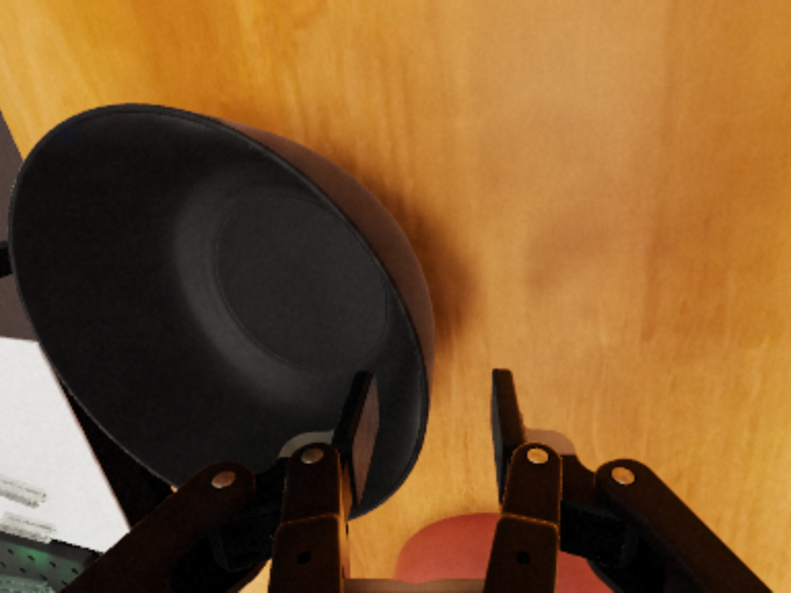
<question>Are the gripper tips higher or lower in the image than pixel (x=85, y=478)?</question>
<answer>higher</answer>
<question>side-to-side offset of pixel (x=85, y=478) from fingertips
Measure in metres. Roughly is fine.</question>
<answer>left: 0.26</answer>
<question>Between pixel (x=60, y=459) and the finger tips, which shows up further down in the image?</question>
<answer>pixel (x=60, y=459)</answer>
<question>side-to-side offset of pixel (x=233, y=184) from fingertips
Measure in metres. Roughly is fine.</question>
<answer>left: 0.09</answer>
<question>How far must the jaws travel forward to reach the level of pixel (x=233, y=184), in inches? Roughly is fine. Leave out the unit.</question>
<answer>3</answer>
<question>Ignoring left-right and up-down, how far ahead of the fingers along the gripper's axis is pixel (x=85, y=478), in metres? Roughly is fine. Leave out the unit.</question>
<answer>0.12</answer>
